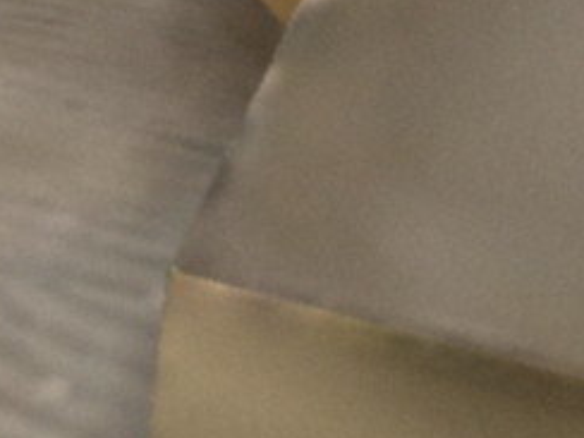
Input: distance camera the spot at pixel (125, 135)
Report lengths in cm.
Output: 17.2
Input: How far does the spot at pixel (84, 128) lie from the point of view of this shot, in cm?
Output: 17.2
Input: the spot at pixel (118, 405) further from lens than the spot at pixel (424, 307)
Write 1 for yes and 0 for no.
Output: 1
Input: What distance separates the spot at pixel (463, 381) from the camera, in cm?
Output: 8.4
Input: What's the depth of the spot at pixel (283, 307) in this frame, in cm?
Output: 8.3
